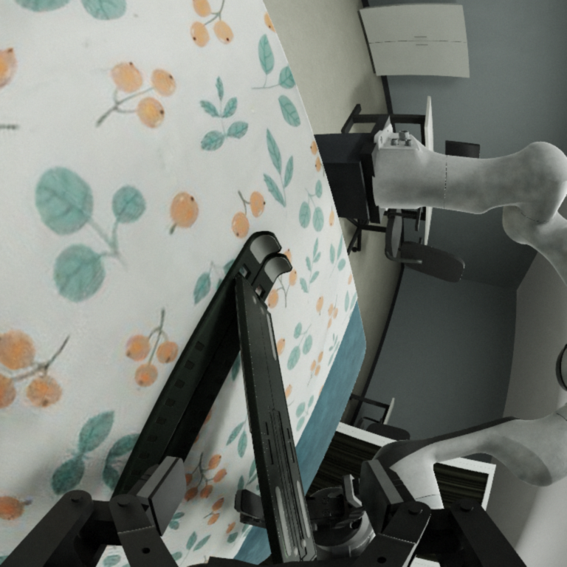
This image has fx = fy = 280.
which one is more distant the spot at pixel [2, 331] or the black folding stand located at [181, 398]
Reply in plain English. The black folding stand located at [181, 398] is the farther one.
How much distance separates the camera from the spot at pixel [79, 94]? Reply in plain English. Approximately 9.6 cm.
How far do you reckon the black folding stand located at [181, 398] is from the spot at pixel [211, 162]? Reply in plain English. Around 18.0 cm, point to point.
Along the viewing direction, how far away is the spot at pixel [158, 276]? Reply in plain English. Roughly 17.1 cm from the viewpoint.
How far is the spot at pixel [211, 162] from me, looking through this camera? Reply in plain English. The depth is 18.9 cm.
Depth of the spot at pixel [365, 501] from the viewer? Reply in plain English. Its depth is about 9.6 cm.
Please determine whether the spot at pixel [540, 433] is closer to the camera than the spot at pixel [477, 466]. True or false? True
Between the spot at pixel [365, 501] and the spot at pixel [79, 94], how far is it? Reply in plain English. ~24.3 cm
